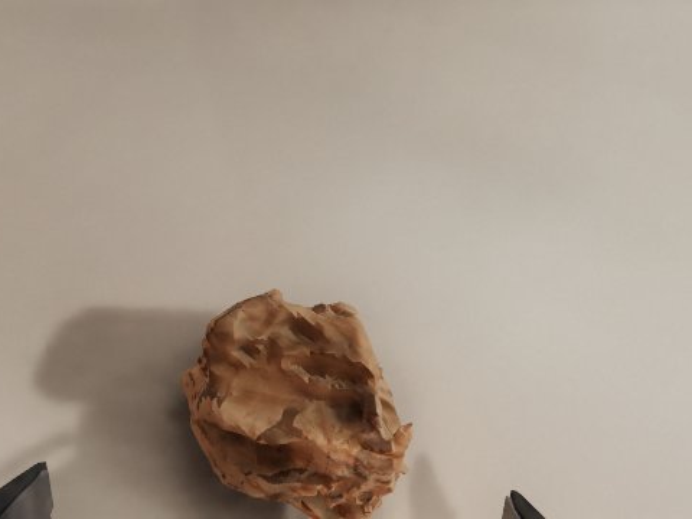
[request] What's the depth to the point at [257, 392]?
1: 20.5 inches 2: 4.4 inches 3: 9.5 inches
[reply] 2: 4.4 inches
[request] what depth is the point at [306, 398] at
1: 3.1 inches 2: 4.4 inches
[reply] 2: 4.4 inches
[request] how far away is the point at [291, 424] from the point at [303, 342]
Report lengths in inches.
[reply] 0.7 inches.
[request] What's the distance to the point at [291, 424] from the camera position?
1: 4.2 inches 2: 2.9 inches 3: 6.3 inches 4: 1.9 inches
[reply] 1: 4.2 inches
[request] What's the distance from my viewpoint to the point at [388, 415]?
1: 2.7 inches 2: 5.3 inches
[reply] 2: 5.3 inches
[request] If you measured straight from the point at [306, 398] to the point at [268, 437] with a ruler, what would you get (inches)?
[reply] 0.4 inches.
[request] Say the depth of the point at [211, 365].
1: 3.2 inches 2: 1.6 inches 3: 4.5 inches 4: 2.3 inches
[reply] 3: 4.5 inches
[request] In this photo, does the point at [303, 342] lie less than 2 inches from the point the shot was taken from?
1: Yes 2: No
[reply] 2: No
